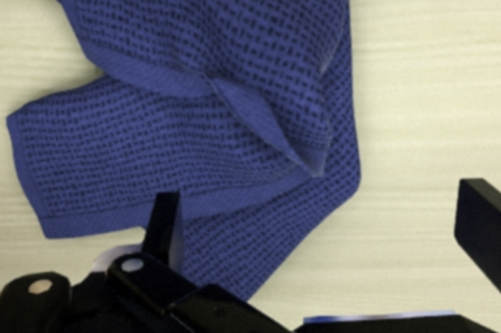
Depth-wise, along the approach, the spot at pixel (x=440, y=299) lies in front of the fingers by twelve centimetres.
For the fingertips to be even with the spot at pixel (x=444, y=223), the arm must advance twelve centimetres.
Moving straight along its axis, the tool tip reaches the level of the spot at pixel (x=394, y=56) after eleven centimetres.
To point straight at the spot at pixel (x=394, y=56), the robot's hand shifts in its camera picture up.
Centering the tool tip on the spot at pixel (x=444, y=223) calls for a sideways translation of ten centimetres right.
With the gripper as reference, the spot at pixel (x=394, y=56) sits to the right.
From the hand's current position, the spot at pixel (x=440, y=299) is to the right.
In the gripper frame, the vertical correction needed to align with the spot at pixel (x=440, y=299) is thirteen centimetres down.
